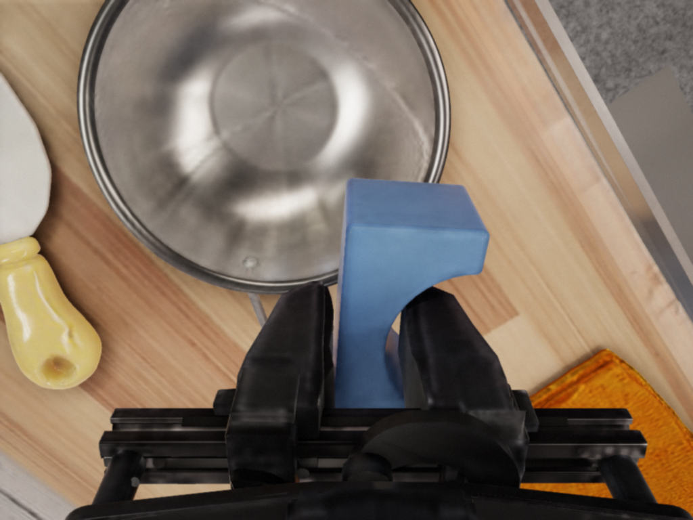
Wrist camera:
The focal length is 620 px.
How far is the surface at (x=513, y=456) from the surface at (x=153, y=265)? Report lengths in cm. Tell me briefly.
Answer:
roughly 14.5 centimetres
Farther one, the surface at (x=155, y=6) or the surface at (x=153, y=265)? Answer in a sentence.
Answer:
The surface at (x=153, y=265) is further away.
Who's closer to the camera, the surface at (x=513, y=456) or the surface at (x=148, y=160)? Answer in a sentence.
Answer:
It looks like the surface at (x=513, y=456) is nearer.
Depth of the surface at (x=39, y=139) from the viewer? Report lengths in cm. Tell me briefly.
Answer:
Roughly 18.6 centimetres from the viewpoint.
